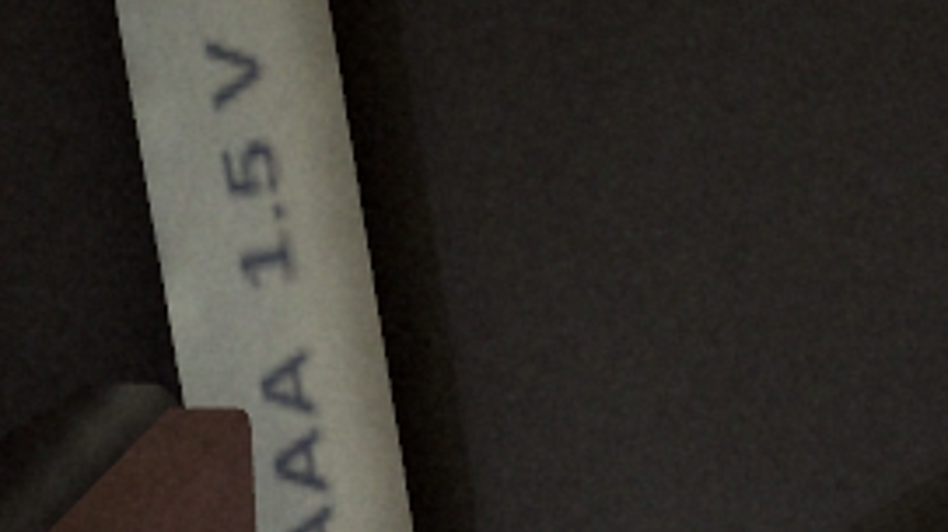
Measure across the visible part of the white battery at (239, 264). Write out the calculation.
Actual size ≈ 1.0 cm
Endpoints: (164, 277), (366, 243)
Size in pixels = √((366 − 164)² + (277 − 243)²) = 205 px
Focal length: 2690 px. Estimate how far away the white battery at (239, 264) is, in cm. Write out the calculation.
Distance from the camera = focal length × actual size ÷ size in pixels = 2690 × 1.0 ÷ 205 = 13.1 cm
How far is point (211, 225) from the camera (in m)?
0.132
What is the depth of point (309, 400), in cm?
13.3
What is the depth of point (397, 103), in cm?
14.1
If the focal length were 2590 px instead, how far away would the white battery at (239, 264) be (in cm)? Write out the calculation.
Distance from the camera = focal length × actual size ÷ size in pixels = 2590 × 1.0 ÷ 205 = 12.6 cm
